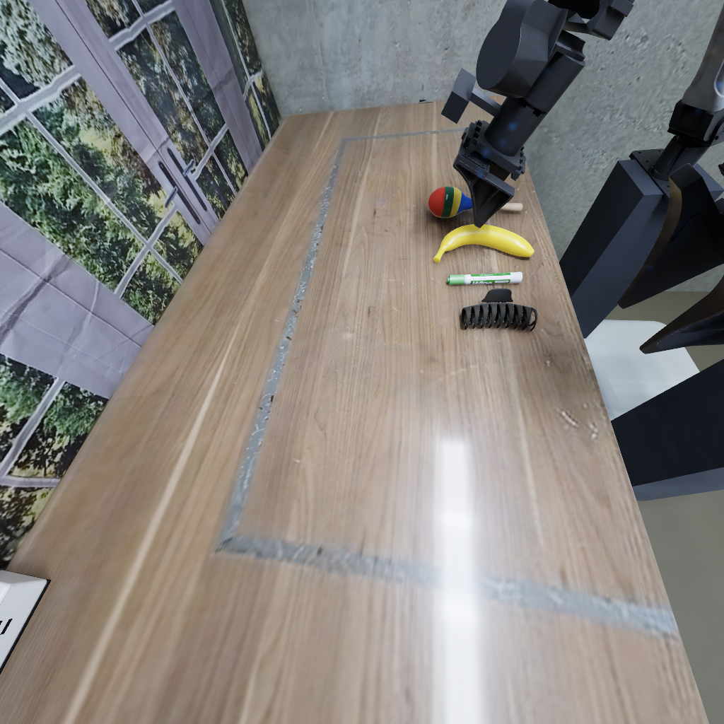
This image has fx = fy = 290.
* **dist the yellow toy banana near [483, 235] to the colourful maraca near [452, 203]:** 10.0 centimetres
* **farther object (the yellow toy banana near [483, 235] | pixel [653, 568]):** The yellow toy banana near [483, 235]
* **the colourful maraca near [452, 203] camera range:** 56.5 centimetres
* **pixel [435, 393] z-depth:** 40.6 centimetres
